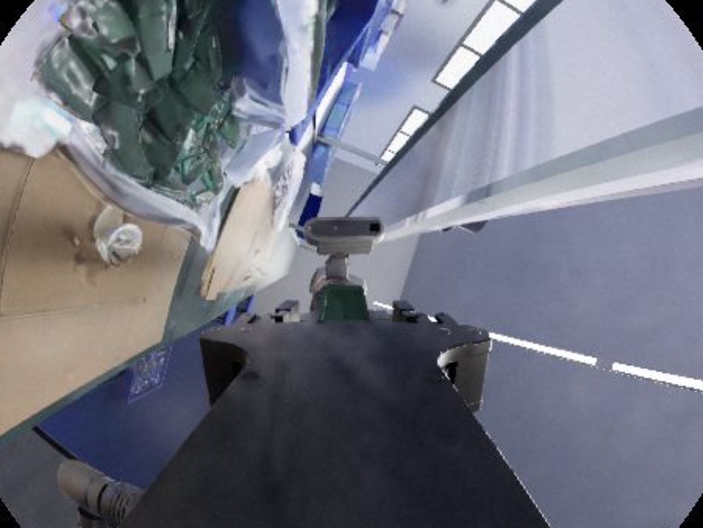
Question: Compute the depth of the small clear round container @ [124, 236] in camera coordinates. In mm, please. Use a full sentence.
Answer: The z-distance from the camera to the small clear round container @ [124, 236] is 229 mm.

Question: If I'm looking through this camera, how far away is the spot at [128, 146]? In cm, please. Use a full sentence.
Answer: The z-distance from the camera to the spot at [128, 146] is 17.9 cm.

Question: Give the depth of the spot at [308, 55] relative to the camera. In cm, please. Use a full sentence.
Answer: From where the picture was taken, the spot at [308, 55] is about 23.3 cm away.

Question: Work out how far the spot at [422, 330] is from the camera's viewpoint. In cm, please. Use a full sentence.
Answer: Measured from the camera, the spot at [422, 330] is 8.4 cm away.

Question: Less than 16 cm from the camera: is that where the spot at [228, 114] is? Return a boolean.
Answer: false

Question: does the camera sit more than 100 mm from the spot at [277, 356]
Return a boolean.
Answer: false

